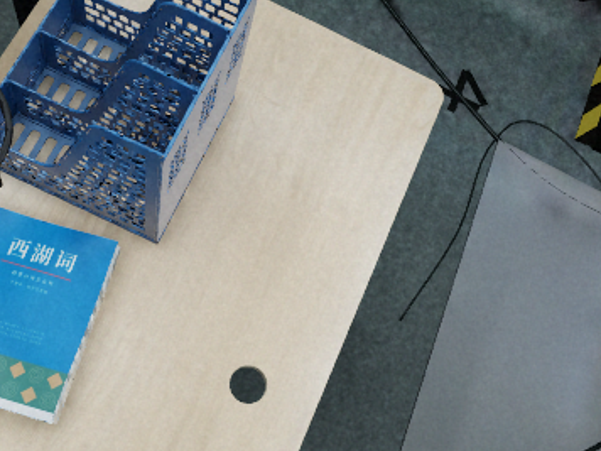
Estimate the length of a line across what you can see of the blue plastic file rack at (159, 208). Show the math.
Physical size: about 26.8 cm
Edge pixels: (39, 25), (223, 118)
Apparent size = sqrt((223 - 39)^2 + (118 - 25)^2) = 206 px
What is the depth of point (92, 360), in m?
0.940
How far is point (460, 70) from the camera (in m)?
1.859
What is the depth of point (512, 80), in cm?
187.6
